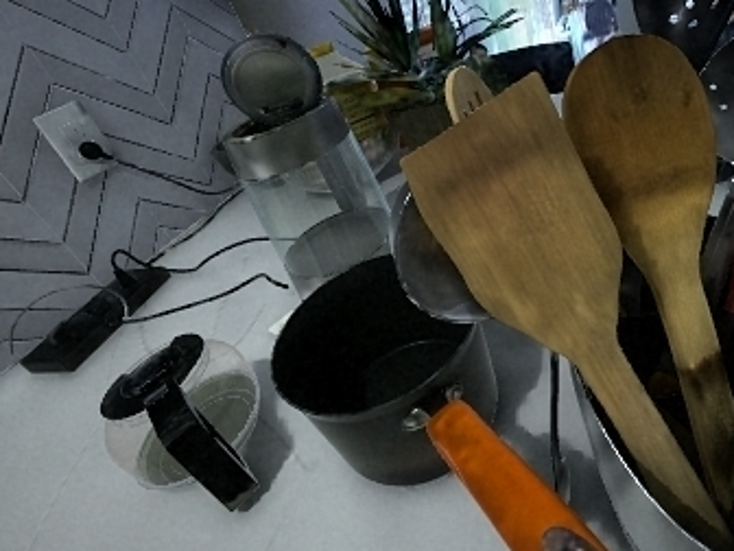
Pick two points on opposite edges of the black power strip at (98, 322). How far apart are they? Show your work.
Actual span ≈ 6.3 cm
Endpoints: (82, 306), (111, 335)
Span in pixels = sqrt((111 - 82)^2 + (335 - 306)^2) = 41 px
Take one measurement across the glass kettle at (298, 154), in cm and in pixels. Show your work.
Actual span ≈ 12.6 cm
Endpoints: (242, 183), (349, 129)
Span in pixels = sqrt((349 - 242)^2 + (183 - 129)^2) = 120 px
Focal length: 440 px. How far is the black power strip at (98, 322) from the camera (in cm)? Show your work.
Distance = focal length * actual span / span in pixels = 440 * 6.3 / 41 = 67.6 cm
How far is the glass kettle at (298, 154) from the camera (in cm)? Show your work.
Distance = focal length * actual span / span in pixels = 440 * 12.6 / 120 = 46.2 cm
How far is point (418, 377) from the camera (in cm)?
42.5
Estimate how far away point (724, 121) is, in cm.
25.9
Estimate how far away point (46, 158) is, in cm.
73.4
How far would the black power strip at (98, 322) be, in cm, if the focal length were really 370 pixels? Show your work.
Distance = focal length * actual span / span in pixels = 370 * 6.3 / 41 = 56.9 cm
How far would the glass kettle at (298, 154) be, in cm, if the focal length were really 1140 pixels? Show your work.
Distance = focal length * actual span / span in pixels = 1140 * 12.6 / 120 = 119.7 cm
